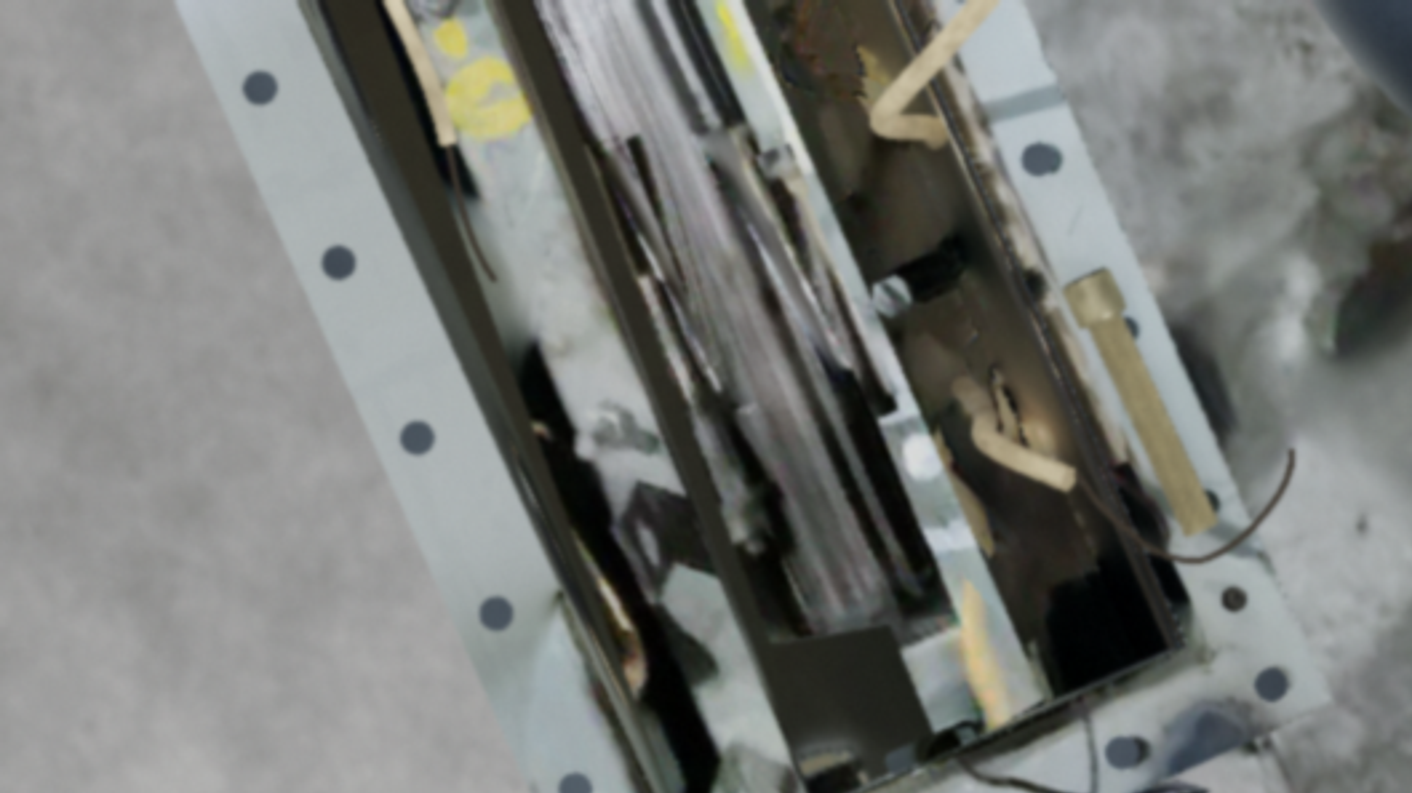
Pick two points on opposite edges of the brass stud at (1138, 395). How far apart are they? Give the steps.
Physical size ≈ 12.0 cm
Opposite edges: (1083, 275), (1201, 533)
Apparent size = √((1201 − 1083)² + (533 − 275)²) = 284 px
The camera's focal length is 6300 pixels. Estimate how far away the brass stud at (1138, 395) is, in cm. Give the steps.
Depth = focal length × physical size ÷ apparent size = 6300 × 12.0 ÷ 284 = 266.2 cm
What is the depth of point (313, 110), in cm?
269.5
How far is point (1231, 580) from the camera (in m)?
2.681
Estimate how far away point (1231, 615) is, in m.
2.681
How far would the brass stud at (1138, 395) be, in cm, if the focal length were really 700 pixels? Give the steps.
Depth = focal length × physical size ÷ apparent size = 700 × 12.0 ÷ 284 = 29.6 cm
